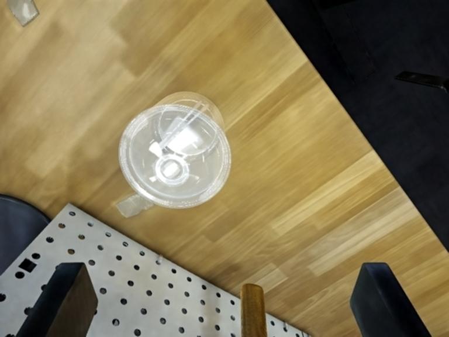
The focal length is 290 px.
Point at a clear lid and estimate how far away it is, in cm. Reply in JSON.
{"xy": [194, 144], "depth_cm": 22.4}
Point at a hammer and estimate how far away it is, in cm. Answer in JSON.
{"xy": [257, 312], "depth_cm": 32.4}
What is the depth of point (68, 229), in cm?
33.9
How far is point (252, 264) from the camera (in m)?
0.42
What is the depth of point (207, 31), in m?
0.29
